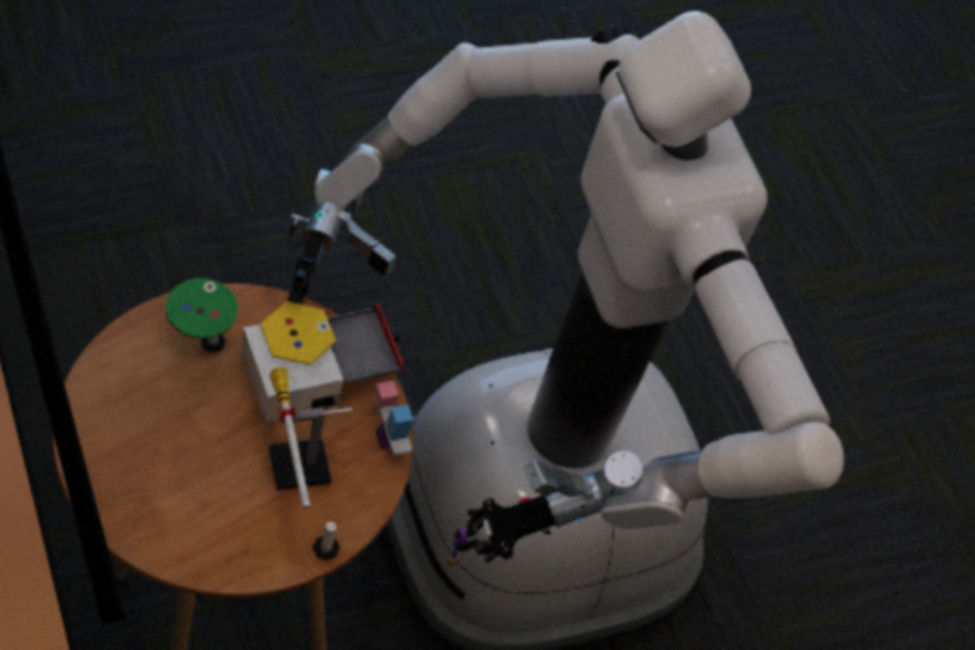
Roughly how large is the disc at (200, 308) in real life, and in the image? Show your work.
Physical span ≈ 12.0 cm
Edge pixels: (166, 308), (238, 308)
Span in the image = 238 − 166 = 72 px
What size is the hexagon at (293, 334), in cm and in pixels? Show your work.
Physical span ≈ 11.4 cm
Edge pixels: (267, 345), (328, 320)
Span in the image = √((328 − 267)² + (345 − 320)²) = 66 px
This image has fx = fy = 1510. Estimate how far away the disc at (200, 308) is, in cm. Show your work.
Distance = focal length × physical span ÷ span in the image = 1510 × 12.0 ÷ 72 = 251.7 cm
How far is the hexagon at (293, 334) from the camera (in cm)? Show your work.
Distance = focal length × physical span ÷ span in the image = 1510 × 11.4 ÷ 66 = 260.8 cm
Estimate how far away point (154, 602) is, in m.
3.14
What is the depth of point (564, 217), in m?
3.89
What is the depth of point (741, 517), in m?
3.46
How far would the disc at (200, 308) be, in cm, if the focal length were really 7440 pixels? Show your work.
Distance = focal length × physical span ÷ span in the image = 7440 × 12.0 ÷ 72 = 1240.0 cm
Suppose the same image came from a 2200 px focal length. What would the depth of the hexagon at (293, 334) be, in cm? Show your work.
Distance = focal length × physical span ÷ span in the image = 2200 × 11.4 ÷ 66 = 380.0 cm
